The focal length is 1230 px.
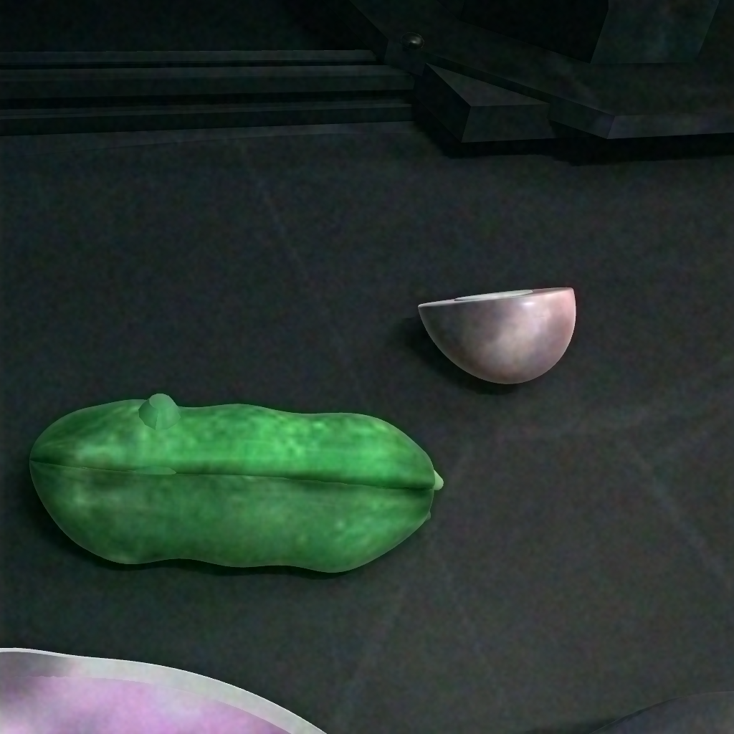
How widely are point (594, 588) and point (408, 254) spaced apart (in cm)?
13.6

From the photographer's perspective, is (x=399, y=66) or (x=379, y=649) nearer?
(x=379, y=649)

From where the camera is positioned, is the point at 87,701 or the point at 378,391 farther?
the point at 378,391

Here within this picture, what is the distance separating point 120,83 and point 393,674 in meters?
0.23

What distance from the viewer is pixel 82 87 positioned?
1.274 feet

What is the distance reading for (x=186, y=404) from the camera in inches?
11.84

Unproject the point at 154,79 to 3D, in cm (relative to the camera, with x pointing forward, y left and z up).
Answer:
(39.8, 6.9, 9.3)

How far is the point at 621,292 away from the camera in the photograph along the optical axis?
0.39m

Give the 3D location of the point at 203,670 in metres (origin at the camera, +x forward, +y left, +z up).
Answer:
(0.239, 0.032, -0.059)

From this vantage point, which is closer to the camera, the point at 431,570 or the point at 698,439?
the point at 431,570

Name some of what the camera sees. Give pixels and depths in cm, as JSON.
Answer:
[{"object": "halved toy food", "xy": [489, 325], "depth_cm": 30.8}, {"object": "green toy vegetable", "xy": [301, 465], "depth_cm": 25.2}]

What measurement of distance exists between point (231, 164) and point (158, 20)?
0.377 feet

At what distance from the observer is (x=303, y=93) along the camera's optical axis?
17.10 inches

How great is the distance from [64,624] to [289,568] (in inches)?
1.94

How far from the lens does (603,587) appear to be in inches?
11.01

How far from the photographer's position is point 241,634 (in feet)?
0.81

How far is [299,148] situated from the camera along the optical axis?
41.9 centimetres

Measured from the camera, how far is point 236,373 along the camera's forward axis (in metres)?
0.32
